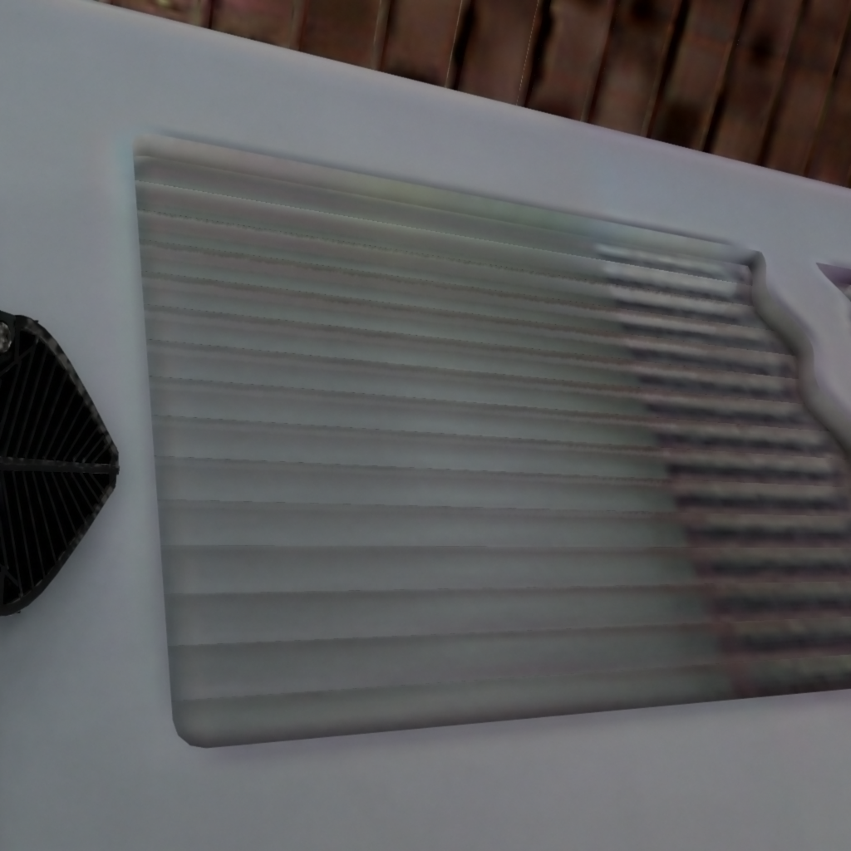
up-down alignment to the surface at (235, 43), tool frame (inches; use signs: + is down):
-5.8
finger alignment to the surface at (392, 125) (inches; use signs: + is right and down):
(1.9, -4.8)
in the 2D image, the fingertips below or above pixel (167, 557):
above
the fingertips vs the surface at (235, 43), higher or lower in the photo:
lower
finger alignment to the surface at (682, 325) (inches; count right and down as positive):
(6.0, -2.2)
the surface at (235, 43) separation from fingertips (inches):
7.5
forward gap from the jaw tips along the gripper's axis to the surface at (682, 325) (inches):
6.8
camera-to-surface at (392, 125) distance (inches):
13.1
